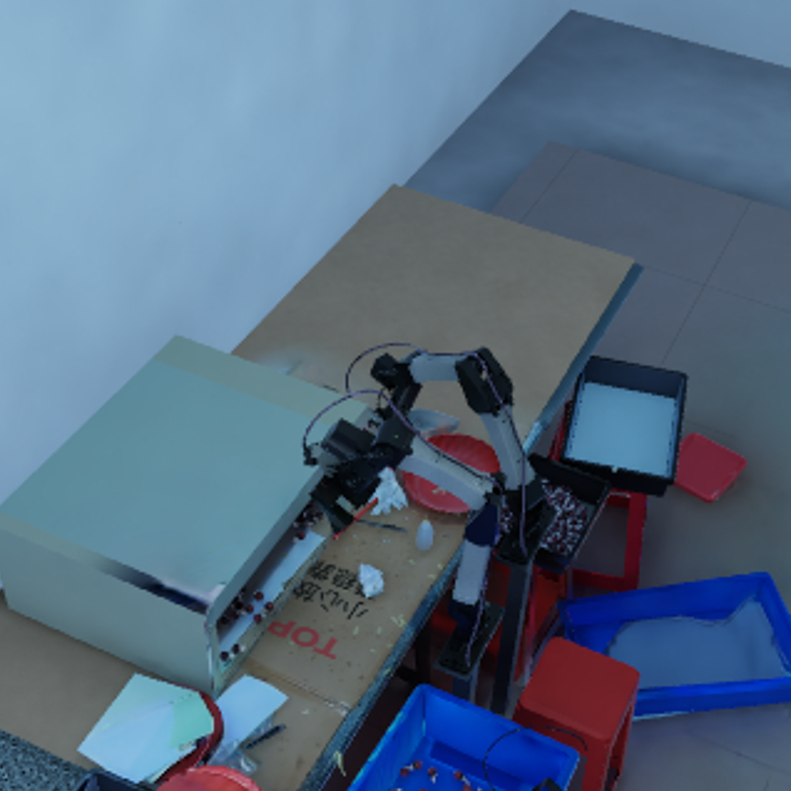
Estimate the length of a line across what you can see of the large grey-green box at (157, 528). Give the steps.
True size ≈ 73.0 cm
Opposite edges: (104, 648), (235, 356)
Size in the image = √((235 − 104)² + (648 − 356)²) = 320 px
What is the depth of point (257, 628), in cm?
269.9
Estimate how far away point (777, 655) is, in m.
3.595
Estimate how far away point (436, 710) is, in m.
2.771
